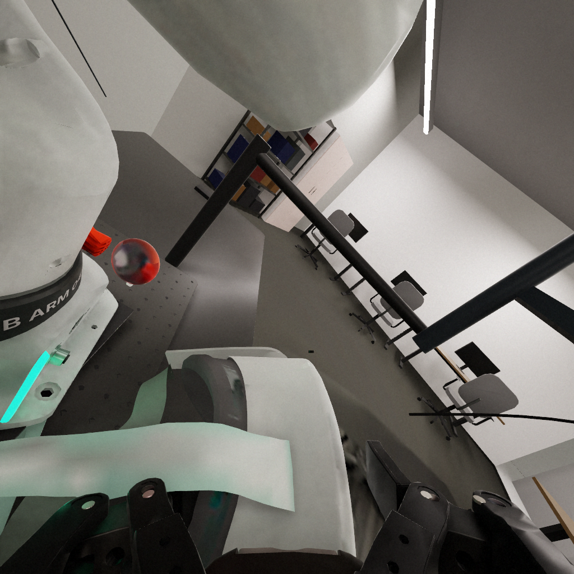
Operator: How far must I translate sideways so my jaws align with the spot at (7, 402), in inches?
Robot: 7.7 inches to the left
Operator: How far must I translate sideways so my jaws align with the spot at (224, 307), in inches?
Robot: 5.7 inches to the left
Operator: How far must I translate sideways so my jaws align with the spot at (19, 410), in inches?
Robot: 8.3 inches to the left
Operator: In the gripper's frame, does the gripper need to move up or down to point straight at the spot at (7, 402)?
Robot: up
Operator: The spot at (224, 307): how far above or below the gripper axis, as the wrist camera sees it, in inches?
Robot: 3.8 inches up
